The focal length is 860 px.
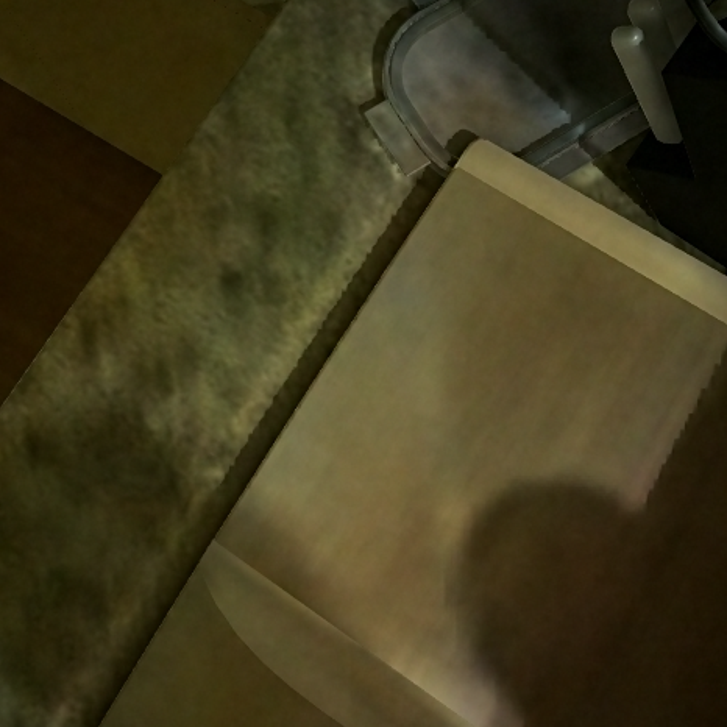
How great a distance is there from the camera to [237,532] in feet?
1.677

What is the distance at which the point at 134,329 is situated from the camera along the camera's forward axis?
0.550 m

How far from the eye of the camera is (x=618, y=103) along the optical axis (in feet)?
1.886

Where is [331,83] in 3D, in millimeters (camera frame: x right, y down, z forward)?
(-22, -191, 584)

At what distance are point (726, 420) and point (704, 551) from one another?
81mm

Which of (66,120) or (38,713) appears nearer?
(38,713)

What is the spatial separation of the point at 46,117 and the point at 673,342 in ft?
4.182

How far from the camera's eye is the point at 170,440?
53.7 centimetres

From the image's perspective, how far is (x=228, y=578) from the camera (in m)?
0.506

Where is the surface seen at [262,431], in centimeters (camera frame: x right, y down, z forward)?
(-6.3, 4.3, 53.9)

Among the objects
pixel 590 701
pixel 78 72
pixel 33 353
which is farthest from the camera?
pixel 33 353

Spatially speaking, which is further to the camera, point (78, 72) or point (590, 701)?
point (78, 72)

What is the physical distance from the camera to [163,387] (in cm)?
54.3

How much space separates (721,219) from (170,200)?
34.7cm

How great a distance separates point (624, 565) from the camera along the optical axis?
512 millimetres

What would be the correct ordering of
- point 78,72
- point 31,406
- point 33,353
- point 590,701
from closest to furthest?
point 590,701 → point 31,406 → point 78,72 → point 33,353

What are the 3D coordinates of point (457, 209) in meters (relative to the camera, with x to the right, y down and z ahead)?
(0.061, -0.099, 0.552)

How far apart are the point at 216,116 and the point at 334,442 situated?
23.6cm

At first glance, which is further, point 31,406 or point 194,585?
point 31,406

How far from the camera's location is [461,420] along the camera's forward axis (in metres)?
0.526

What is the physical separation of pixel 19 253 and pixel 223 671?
44.37 inches

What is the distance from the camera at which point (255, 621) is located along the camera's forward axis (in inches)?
19.75

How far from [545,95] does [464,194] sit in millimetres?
98
